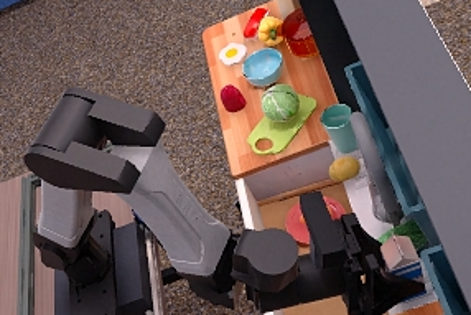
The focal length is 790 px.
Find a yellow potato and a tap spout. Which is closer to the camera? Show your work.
Yellow potato: at (351, 169), depth ≈ 114.2 cm
Tap spout: at (371, 160), depth ≈ 91.5 cm
Comparison: 91.5 < 114.2
Closer: tap spout
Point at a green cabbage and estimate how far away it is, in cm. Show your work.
Position in the image: (280, 101)
Endpoints: (262, 103), (299, 103)
Size in the image = 299 − 262 = 37 px
Actual size ≈ 5.8 cm
Depth = focal length × actual size ÷ size in the image = 790 × 5.8 ÷ 37 = 123.8 cm
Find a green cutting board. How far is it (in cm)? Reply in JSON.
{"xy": [279, 141], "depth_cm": 126.1}
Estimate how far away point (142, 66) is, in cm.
243.0
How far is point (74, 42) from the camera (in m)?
2.666
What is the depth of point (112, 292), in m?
1.110
